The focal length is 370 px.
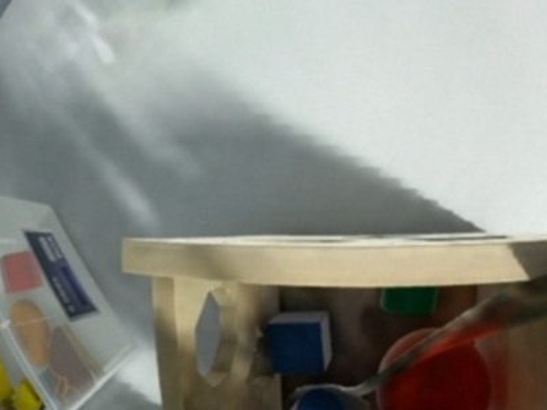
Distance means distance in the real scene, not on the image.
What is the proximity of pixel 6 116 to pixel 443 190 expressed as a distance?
16.85 inches

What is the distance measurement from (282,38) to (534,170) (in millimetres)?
188

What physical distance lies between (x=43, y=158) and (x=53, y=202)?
45 mm

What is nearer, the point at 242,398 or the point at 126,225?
the point at 242,398

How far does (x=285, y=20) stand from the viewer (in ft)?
0.76

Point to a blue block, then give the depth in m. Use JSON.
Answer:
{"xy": [292, 349], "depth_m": 0.188}

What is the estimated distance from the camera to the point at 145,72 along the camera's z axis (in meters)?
0.26

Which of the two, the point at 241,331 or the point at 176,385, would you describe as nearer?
the point at 176,385

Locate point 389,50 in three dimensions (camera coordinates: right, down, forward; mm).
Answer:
(73, -99, 211)

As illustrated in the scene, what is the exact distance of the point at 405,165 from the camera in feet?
0.69

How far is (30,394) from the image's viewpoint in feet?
0.96

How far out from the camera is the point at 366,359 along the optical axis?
20.4 cm

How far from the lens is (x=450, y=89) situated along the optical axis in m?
0.20

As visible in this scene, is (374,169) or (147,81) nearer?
(374,169)

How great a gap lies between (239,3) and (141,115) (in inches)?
4.43

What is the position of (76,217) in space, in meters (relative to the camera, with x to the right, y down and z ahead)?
(-0.171, 0.013, 0.285)

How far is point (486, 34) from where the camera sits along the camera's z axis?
191mm

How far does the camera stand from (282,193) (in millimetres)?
232
